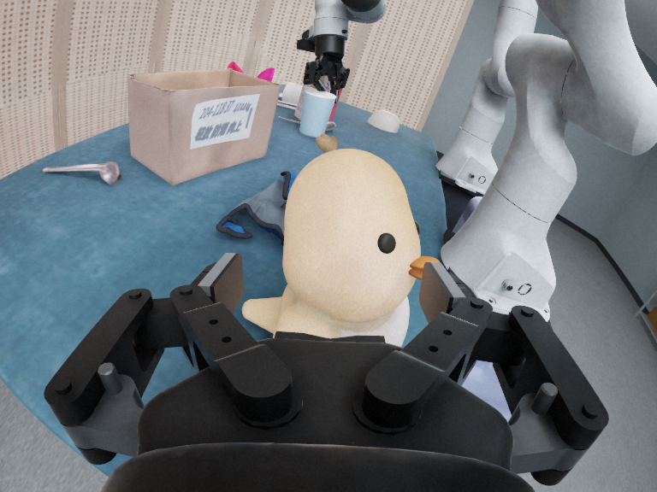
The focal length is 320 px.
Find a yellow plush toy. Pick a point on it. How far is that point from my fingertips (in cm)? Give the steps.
Where the fingertips would meet: pixel (332, 271), depth ~ 15.3 cm
Yellow plush toy: pixel (342, 232), depth ~ 16.3 cm
Forward = object depth - fingertip depth = 16.3 - 15.3 = 1.0 cm
Right of the fingertips ~ 0.5 cm
Down from the fingertips ~ -1.9 cm
Distance = sqrt(forward**2 + right**2 + down**2) = sqrt(1.0**2 + 0.5**2 + (-1.9)**2) = 2.2 cm
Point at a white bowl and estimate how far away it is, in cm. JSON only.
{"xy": [393, 123], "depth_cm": 107.6}
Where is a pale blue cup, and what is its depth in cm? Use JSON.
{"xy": [316, 108], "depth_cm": 72.4}
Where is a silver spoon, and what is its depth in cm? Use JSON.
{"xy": [110, 170], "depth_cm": 39.0}
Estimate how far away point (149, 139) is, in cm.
41.7
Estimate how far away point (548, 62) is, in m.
0.29
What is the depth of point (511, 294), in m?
0.42
